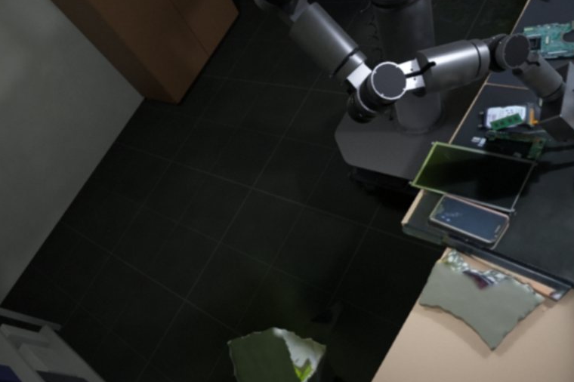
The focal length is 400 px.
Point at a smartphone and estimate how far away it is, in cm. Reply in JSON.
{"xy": [468, 223], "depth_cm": 95.3}
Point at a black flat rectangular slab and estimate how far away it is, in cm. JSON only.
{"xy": [541, 281], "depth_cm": 83.1}
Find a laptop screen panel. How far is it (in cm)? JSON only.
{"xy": [481, 170], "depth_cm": 99.9}
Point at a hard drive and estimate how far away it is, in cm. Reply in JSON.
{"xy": [521, 109], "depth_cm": 101.9}
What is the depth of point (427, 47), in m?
1.251
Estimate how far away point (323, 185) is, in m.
2.109
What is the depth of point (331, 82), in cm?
241.1
